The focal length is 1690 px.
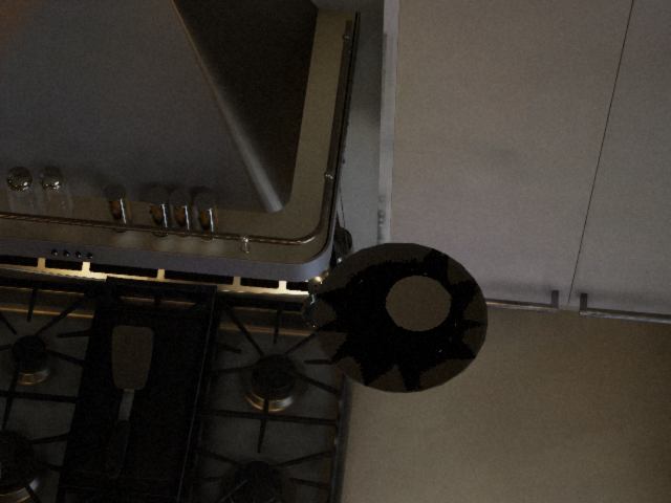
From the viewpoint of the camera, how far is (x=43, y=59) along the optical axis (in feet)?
7.87

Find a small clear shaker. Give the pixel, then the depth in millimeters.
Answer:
(55, 205), 2436 millimeters

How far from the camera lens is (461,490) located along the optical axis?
10.242 feet

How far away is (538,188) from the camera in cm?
248.7

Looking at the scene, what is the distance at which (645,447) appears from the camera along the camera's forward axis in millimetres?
3169

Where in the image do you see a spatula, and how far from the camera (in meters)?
(128, 348), 3.159 meters

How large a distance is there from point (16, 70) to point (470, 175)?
2.213ft

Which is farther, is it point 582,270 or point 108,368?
point 108,368

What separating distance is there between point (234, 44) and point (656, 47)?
24.40 inches

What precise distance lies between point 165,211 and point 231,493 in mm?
831

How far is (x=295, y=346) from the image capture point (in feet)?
10.63

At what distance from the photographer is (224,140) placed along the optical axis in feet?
7.98

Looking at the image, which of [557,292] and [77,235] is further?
[557,292]

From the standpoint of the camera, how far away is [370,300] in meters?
1.45

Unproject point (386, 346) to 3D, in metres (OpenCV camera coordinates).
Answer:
(0.043, 0.080, 1.423)

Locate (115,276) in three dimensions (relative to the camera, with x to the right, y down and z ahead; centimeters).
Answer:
(-43.2, 4.8, 331.2)

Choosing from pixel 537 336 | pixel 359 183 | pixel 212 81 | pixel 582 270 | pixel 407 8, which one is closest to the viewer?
pixel 407 8

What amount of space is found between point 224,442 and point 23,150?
0.93 meters

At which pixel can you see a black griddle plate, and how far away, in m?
(157, 399), 3.151 m

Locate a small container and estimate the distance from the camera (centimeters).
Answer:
(177,215), 241.0 centimeters

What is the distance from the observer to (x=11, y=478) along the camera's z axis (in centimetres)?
312.6
